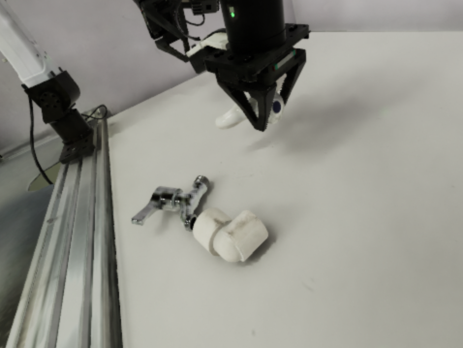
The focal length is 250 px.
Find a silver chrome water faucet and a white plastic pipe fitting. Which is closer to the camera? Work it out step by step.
Silver chrome water faucet: at (165, 194), depth ≈ 30.5 cm
White plastic pipe fitting: at (216, 231), depth ≈ 22.8 cm
Depths: 22.8 < 30.5
Closer: white plastic pipe fitting
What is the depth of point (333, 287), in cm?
19.2
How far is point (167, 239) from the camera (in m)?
0.283
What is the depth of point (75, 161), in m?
0.521
